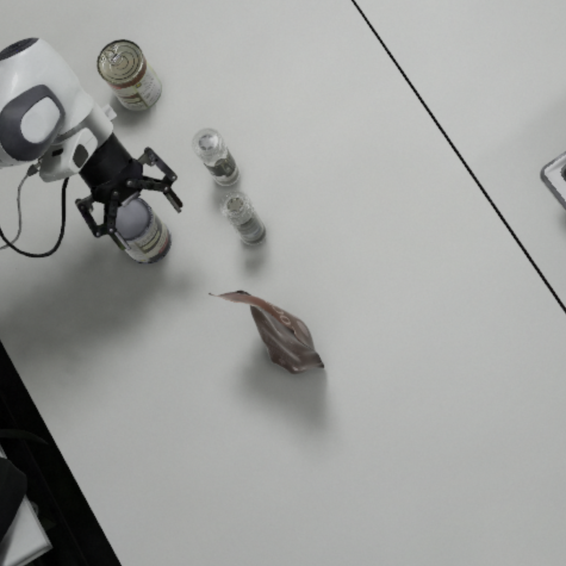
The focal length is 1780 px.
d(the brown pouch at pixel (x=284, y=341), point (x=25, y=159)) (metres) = 0.5
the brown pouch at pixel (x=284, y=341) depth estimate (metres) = 2.6
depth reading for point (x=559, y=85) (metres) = 2.7
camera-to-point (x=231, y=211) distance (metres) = 2.6
